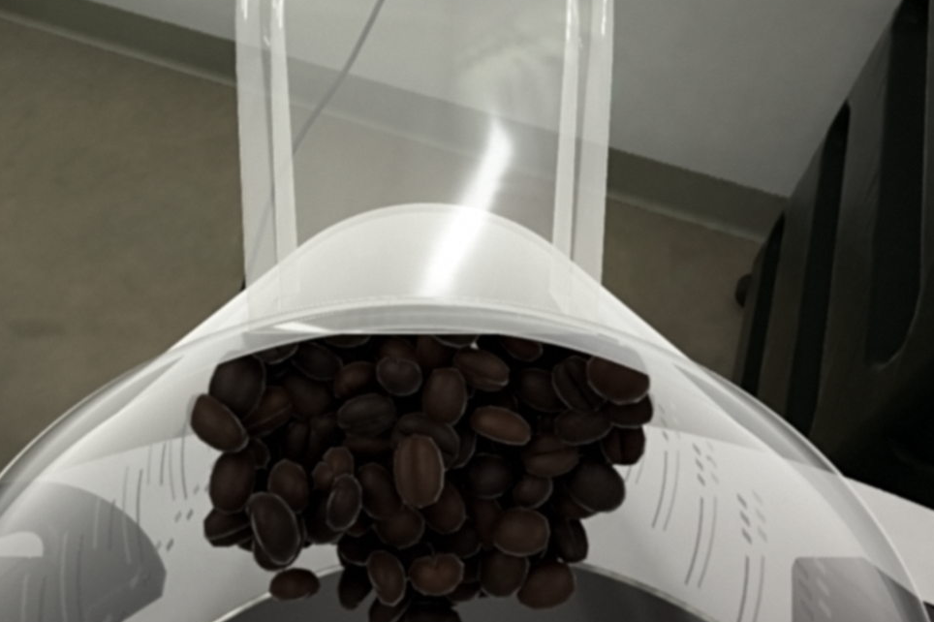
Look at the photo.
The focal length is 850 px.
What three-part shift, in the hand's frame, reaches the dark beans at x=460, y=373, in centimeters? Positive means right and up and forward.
(0.5, 2.5, 2.5)
